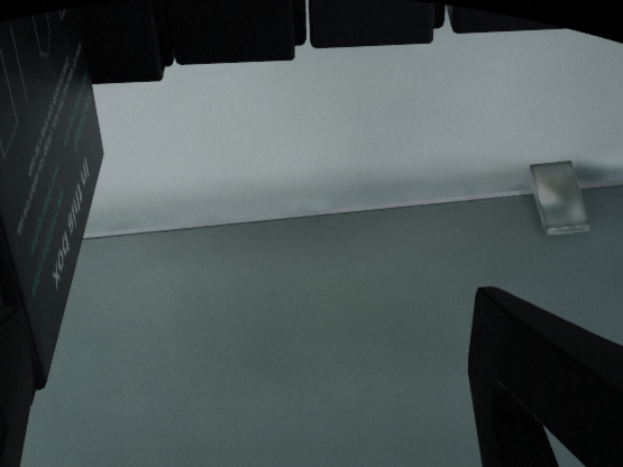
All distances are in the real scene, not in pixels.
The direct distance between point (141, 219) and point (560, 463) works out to 36.6cm.
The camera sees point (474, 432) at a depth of 57.7cm.
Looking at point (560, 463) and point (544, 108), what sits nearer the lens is point (560, 463).
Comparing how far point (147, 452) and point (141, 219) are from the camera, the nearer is point (147, 452).
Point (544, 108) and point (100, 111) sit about 31.4cm from each other.
